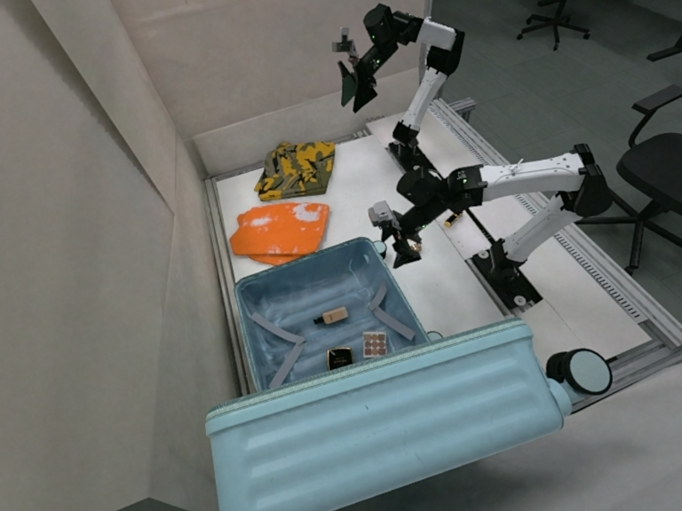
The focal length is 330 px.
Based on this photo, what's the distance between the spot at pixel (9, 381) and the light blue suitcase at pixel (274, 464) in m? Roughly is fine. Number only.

0.26

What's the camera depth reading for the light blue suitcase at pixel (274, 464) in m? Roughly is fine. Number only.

0.35

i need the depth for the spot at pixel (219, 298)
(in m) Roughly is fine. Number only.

1.09

